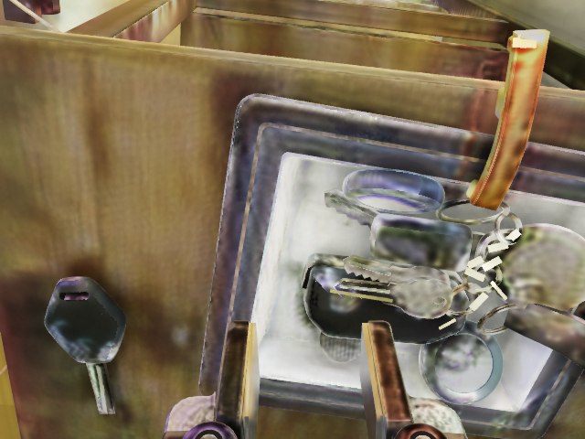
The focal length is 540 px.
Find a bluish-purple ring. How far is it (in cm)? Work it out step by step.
Position in the image: (365, 185)
Edges: (342, 184), (445, 197)
Size in the image = sqrt((445 - 342)**2 + (197 - 184)**2) = 104 px
Real size ~ 3.6 cm
Distance from the camera = focal length * real size / size in the image = 540 * 3.6 / 104 = 18.7 cm
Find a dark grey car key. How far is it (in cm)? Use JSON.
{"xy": [74, 308], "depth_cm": 23.6}
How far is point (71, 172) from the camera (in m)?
0.219
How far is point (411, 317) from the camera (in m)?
0.228
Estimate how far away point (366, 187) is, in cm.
18.8
